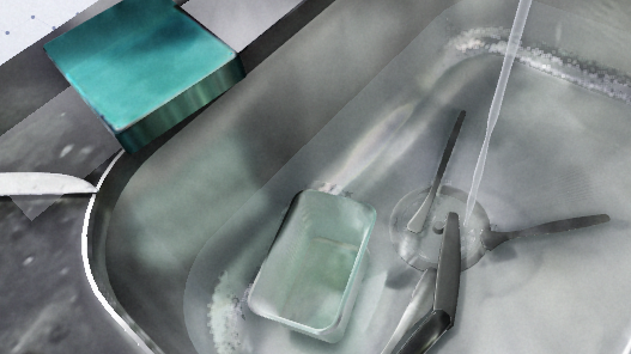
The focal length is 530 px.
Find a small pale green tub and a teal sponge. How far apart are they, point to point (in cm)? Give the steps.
Small pale green tub: pixel (319, 255), depth ≈ 43.6 cm
Teal sponge: pixel (176, 61), depth ≈ 31.9 cm
Offset in the image plane ≈ 16.5 cm
Depth offset = 43.6 - 31.9 = 11.7 cm
Distance = √(offset in the image plane² + depth offset²) = √(16.5² + 11.7²) = 20.2 cm
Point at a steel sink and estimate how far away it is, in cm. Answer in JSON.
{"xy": [162, 225], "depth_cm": 34.7}
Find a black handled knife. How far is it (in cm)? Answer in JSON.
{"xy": [411, 352], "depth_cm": 37.3}
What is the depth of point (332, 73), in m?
0.426
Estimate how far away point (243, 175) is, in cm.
39.6
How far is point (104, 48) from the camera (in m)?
0.336
